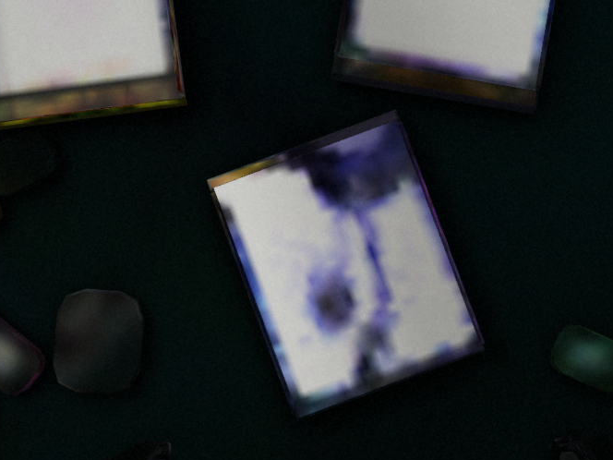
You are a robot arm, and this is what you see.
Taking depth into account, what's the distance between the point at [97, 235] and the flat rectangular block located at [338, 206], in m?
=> 0.033m
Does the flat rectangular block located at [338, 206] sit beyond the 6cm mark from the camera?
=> Yep
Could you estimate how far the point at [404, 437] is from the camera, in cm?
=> 14.0cm
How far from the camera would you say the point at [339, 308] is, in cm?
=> 13.5cm
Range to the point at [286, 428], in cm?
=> 14.0cm
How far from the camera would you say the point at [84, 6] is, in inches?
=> 5.4in
